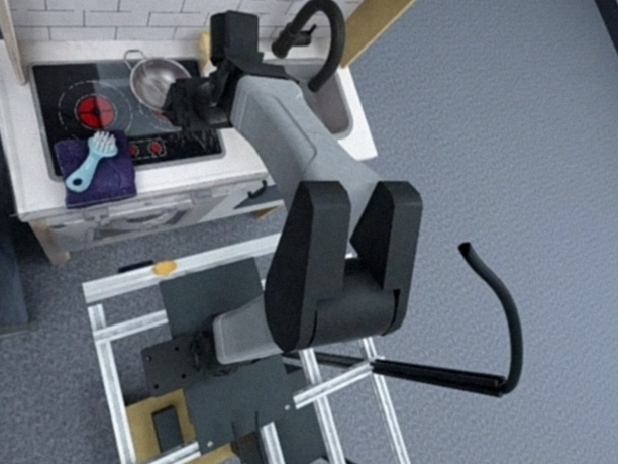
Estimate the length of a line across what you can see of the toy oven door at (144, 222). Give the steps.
True size ≈ 33.5 cm
Edge pixels: (52, 240), (212, 209)
Size in the image = √((212 - 52)² + (240 - 209)²) = 163 px
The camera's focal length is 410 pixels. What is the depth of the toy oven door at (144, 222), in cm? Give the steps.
Distance = focal length · true size / size in the image = 410 · 33.5 / 163 = 84.3 cm
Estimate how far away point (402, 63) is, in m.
1.910
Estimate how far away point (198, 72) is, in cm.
74.4
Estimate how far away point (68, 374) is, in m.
1.103
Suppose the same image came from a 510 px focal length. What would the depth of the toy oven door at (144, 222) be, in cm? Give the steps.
Distance = focal length · true size / size in the image = 510 · 33.5 / 163 = 104.8 cm
